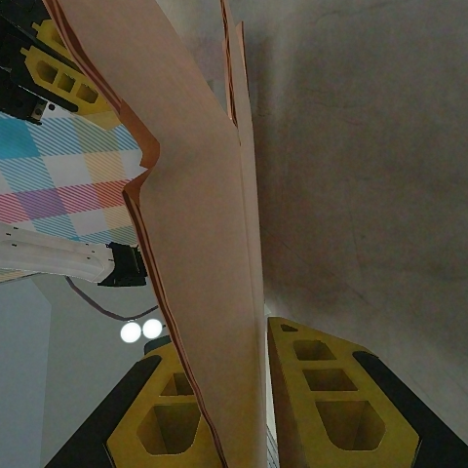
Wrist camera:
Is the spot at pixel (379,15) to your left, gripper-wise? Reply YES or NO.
NO
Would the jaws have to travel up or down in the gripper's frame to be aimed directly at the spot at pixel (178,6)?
Move up.
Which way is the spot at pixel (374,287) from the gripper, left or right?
My answer: right.
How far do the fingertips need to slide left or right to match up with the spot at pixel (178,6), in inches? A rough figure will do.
3 in left, more or less.
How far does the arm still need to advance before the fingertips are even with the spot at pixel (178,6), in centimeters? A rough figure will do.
I'd say 24 cm.
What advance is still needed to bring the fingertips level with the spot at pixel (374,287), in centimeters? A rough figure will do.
That'd be 2 cm.
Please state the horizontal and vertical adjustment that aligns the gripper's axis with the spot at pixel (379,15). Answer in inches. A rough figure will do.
You'd move 2 in right and 4 in up.
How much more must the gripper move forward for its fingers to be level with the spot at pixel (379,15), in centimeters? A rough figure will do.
Still 3 cm.
